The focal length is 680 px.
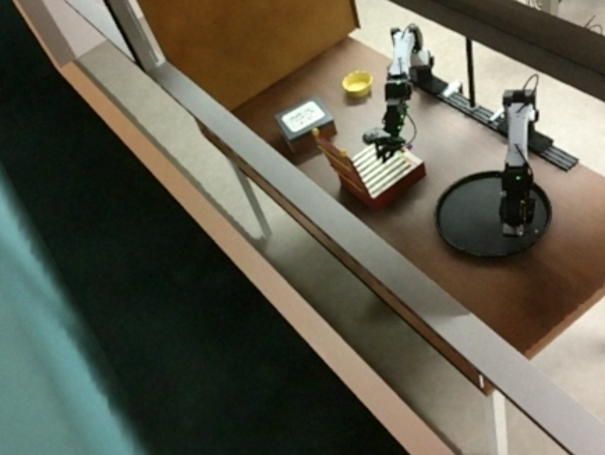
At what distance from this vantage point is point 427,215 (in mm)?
2319

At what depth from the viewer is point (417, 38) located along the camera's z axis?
2.298 m

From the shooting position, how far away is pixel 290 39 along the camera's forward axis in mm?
2908

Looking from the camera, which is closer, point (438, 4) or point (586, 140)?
point (438, 4)

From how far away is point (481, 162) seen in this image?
7.899 feet

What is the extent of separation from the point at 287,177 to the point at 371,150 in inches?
21.50

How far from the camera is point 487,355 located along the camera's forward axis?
153.9 cm

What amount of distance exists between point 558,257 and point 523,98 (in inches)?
19.30

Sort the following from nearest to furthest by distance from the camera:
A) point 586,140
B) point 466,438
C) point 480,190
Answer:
point 480,190
point 466,438
point 586,140

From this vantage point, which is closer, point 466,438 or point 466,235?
point 466,235

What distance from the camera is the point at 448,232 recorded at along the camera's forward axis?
2248 mm

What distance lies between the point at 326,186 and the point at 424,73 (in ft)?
1.961

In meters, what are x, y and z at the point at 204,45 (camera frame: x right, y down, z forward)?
(-0.392, -0.726, 2.689)

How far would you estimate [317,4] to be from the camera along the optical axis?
2.883 metres

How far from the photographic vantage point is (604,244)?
2.085m

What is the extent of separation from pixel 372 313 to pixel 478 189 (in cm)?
88.9

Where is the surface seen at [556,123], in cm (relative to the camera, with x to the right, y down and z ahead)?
(125.9, -51.5, 343.2)
